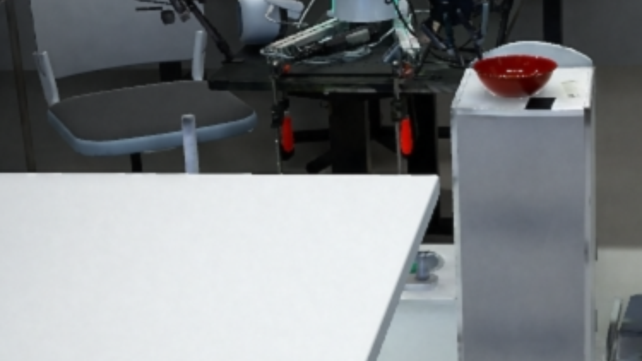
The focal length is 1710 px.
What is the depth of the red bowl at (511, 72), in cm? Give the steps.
Physical size ≈ 13.4 cm
Edge pixels: (478, 76), (550, 76)
Size in the image = 550 - 478 = 72 px
Depth = focal length · physical size / size in the image = 1710 · 13.4 / 72 = 318.2 cm
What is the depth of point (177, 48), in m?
4.573
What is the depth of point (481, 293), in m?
3.270
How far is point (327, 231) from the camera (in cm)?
182.2
